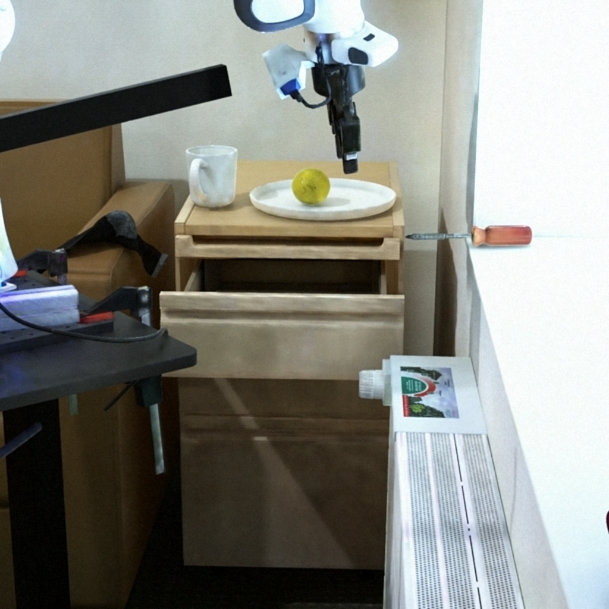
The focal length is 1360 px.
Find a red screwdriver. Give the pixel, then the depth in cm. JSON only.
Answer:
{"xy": [496, 236], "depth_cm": 201.4}

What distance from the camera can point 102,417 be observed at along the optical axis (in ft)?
7.44

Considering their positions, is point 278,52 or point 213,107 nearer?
point 278,52

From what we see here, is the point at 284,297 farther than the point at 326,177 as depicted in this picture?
No

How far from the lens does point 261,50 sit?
2962 mm

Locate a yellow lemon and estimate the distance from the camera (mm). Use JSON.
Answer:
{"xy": [315, 182], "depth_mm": 2396}

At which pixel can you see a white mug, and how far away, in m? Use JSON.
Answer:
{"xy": [208, 182], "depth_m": 2.416}

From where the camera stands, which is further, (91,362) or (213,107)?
(213,107)

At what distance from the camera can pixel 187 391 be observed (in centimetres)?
240.5

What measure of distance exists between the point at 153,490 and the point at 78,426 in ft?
1.45

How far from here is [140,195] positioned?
2.71m

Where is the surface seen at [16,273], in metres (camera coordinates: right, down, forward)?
(-0.413, -0.044, 1.951)

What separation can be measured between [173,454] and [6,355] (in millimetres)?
1331

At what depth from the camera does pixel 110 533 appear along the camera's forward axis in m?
2.33

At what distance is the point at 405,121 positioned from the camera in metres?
2.99

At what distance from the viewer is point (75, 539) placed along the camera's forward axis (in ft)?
7.67

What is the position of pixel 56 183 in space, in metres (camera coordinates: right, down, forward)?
(-0.498, -0.243, 2.734)

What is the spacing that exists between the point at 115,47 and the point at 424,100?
686 mm

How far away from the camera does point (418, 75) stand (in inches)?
116.62

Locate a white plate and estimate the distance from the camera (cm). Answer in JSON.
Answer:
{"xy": [372, 201], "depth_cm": 245.9}

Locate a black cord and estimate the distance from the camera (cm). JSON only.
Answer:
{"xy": [106, 339], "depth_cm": 164.2}

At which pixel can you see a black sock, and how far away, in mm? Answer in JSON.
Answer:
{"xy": [114, 232], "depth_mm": 2314}

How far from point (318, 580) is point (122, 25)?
1.26 m
